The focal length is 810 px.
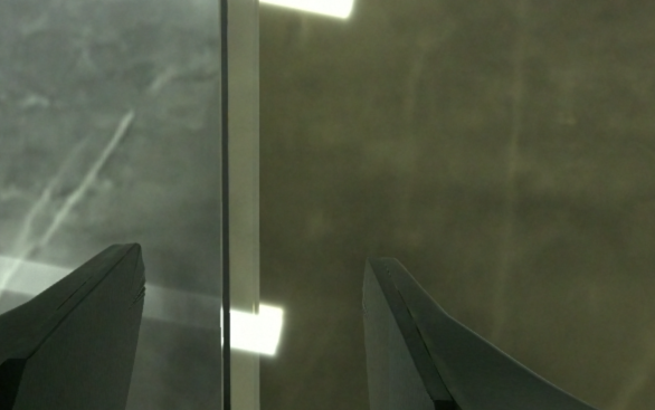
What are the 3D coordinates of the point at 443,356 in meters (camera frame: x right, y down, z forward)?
(0.014, 0.019, 0.099)

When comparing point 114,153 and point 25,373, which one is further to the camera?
point 114,153

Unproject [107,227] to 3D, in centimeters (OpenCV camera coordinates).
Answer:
(-4.9, 0.5, 17.8)

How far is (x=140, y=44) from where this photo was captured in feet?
0.572

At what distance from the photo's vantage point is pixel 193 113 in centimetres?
17.6

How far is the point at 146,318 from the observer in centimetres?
18.1

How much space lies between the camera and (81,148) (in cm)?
17.6

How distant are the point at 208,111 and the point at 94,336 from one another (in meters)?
0.070

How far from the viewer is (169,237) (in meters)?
0.179

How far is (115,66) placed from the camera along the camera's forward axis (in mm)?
175

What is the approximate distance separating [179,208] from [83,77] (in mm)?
35

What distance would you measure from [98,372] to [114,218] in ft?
0.198

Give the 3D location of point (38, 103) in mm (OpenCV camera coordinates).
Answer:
(-63, -22, 175)

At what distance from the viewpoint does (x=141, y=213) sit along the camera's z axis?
0.178m

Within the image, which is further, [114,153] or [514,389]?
[114,153]

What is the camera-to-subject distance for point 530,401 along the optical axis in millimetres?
85

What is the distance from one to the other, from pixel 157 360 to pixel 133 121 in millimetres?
54

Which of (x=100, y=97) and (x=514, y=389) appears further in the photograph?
(x=100, y=97)

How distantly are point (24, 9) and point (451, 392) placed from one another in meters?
0.132

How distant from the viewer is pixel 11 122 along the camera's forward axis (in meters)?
0.175

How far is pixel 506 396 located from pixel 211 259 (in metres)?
0.104
